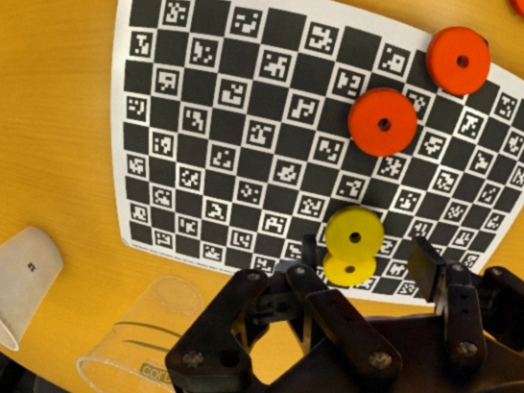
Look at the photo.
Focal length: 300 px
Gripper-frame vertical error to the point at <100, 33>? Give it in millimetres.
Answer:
up: 138 millimetres
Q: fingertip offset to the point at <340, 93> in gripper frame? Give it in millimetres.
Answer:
left: 15 millimetres; up: 86 millimetres; forward: 9 millimetres
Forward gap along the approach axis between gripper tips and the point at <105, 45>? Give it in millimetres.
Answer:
approx. 17 millimetres
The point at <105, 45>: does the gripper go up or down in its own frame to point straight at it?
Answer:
up
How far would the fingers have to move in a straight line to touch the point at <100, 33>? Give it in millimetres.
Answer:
approx. 220 millimetres
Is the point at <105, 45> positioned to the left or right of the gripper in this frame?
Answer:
left
